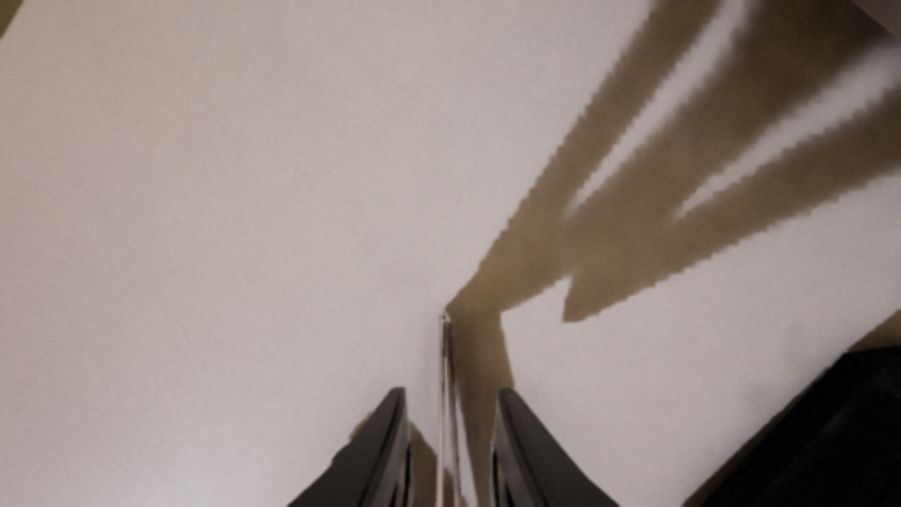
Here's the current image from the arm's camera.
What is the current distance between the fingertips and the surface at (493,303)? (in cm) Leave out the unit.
3.0
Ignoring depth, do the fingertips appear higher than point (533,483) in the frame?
yes
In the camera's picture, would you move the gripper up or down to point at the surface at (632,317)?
up
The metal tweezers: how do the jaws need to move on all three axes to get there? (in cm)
0.2 to the left, 1.2 up, 1.2 forward
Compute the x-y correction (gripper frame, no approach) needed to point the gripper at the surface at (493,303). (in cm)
1.2 to the right, 1.7 up
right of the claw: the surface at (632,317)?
yes
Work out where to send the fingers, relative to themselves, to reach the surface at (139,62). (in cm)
7.6 to the left, 7.7 up, 3.7 forward
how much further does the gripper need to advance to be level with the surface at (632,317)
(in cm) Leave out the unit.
2.0
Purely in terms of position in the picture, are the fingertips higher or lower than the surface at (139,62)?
lower
